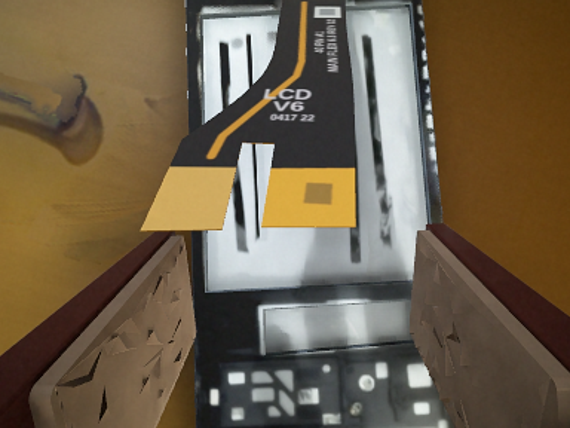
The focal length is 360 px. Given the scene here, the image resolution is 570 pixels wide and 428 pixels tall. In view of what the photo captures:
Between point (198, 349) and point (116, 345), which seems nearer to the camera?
point (116, 345)

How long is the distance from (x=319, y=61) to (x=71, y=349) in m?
0.07

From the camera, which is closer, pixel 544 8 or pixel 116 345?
pixel 116 345

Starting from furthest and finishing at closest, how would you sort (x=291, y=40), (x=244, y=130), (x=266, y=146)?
(x=266, y=146) → (x=291, y=40) → (x=244, y=130)

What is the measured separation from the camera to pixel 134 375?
4.7cm

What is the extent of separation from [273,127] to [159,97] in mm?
68

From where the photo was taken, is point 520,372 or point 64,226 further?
point 64,226

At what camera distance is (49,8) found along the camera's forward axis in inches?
4.83

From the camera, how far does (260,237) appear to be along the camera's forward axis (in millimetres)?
109

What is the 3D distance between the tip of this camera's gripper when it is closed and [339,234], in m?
0.04

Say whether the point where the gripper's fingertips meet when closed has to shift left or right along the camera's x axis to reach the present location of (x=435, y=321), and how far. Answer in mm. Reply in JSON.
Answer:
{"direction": "right", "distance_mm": 21}

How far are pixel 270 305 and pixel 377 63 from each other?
8.1 centimetres

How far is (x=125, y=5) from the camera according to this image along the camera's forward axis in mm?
122

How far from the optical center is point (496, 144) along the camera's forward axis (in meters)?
0.11

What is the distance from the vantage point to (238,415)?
0.10 m

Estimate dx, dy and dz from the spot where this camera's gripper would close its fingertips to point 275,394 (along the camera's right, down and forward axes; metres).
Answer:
(-0.006, 0.037, 0.031)

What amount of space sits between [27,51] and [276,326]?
0.12 m

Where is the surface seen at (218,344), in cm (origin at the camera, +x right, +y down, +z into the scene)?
(-1.9, 3.7, 10.4)

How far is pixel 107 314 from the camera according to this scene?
4.4 cm

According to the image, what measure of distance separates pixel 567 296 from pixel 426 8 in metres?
0.10

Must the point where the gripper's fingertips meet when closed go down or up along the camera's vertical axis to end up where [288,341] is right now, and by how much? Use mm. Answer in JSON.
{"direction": "down", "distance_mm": 23}

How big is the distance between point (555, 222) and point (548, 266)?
1.4 centimetres

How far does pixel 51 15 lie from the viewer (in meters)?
0.12

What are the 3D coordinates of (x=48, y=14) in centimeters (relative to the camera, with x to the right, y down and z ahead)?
(-7.8, -6.6, 12.3)

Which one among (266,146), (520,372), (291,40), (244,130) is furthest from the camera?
(266,146)

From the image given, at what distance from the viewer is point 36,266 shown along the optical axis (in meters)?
0.11

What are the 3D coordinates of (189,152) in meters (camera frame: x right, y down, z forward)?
(-0.016, -0.011, 0.063)
